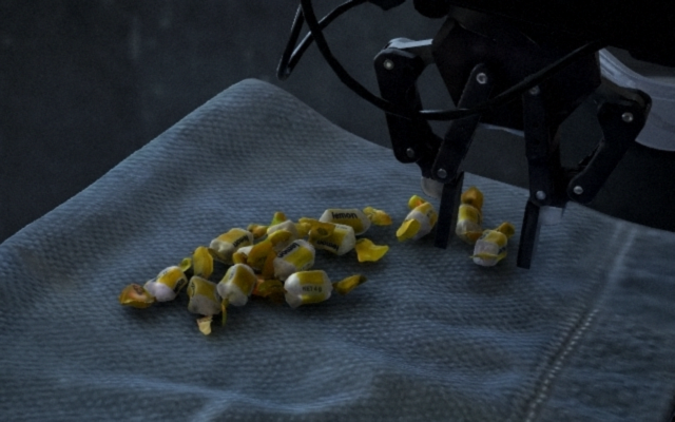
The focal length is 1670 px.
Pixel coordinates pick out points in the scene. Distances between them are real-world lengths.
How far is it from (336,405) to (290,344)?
0.184ft

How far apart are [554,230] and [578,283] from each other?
49 millimetres

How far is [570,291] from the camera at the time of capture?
0.864 metres

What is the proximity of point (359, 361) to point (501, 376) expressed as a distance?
0.069m

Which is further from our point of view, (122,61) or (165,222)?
(122,61)

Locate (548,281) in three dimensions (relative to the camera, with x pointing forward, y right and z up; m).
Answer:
(0.872, 0.111, -0.037)

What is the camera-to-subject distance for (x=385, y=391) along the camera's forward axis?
0.754m

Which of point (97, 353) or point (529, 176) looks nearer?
point (97, 353)

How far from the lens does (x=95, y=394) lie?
2.408 ft

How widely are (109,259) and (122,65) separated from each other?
25.9 cm

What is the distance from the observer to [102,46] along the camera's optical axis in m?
1.102

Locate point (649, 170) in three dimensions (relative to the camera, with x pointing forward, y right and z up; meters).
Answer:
(1.022, 0.191, 0.025)

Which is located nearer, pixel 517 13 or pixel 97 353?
pixel 517 13

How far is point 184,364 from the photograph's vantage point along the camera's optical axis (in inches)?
30.13

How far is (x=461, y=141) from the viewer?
2.703 feet

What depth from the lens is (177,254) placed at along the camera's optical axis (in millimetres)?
857

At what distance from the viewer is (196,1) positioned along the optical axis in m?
1.193
